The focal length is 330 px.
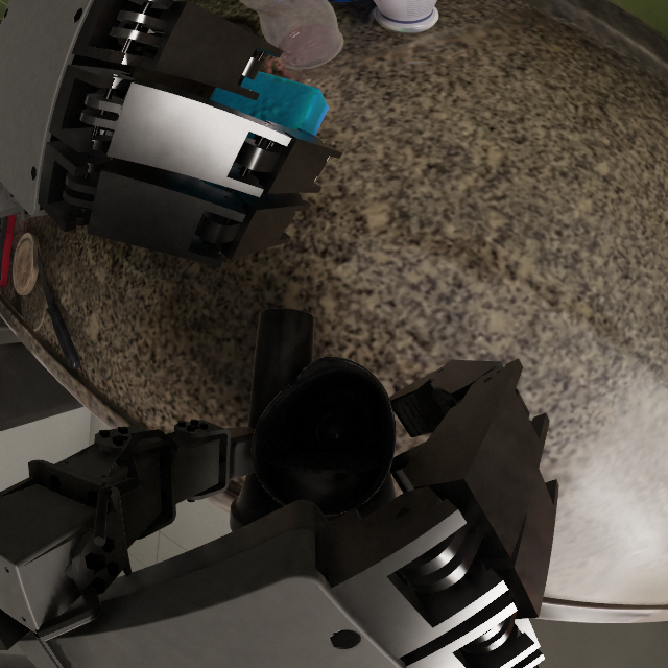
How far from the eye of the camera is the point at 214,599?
0.133 feet

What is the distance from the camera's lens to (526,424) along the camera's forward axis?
7.7 cm

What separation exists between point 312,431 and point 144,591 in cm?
16.0

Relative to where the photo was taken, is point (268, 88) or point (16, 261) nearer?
point (268, 88)

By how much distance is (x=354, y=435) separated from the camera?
0.205 meters

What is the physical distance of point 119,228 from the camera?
9.5cm

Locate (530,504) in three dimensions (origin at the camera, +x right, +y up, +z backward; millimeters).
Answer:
(53, -46, -70)

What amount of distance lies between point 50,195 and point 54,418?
191.1cm

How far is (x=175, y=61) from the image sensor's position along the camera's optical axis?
0.232 ft

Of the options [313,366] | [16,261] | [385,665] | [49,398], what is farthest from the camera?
[49,398]

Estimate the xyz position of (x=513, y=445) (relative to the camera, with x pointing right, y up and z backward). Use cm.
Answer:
(4.3, -2.6, -6.8)

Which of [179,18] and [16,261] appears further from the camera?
[16,261]

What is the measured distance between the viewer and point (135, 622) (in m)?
0.038

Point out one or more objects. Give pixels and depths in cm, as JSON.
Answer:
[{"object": "knife", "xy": [67, 344], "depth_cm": 30.1}]

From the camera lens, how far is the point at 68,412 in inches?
54.71

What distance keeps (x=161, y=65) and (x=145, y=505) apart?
0.145 meters

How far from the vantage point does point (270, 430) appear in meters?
0.171

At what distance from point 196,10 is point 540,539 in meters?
0.183
